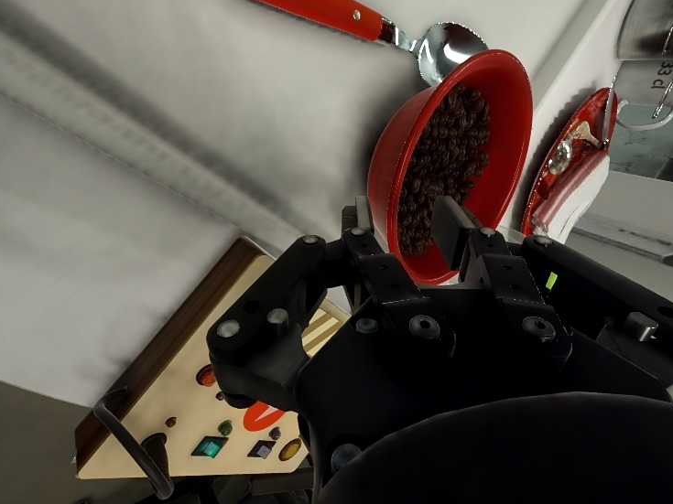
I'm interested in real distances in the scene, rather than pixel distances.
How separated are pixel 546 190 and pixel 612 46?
0.217 meters

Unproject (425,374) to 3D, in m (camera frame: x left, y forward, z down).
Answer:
(-0.019, 0.070, 0.027)

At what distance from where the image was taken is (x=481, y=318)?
3.44 inches

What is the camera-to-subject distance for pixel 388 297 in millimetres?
84

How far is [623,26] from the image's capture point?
419 millimetres

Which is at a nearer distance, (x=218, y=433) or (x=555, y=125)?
(x=218, y=433)

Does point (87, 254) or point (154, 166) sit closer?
point (154, 166)

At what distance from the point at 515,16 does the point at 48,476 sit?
4.969 feet

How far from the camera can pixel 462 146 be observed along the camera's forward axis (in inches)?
9.93

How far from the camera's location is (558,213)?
482 millimetres

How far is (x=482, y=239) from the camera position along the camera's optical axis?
120 mm

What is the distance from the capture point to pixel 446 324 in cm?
7.3

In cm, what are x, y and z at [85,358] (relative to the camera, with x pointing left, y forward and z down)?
(13.4, 16.8, 5.7)

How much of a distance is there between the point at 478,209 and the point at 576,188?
0.306 meters

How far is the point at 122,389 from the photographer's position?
0.173 m

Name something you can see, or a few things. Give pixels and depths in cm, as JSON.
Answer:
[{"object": "folded towel", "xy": [569, 198], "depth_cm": 48.3}]

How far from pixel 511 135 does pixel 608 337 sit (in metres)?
0.214

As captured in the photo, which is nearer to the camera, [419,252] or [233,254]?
[233,254]
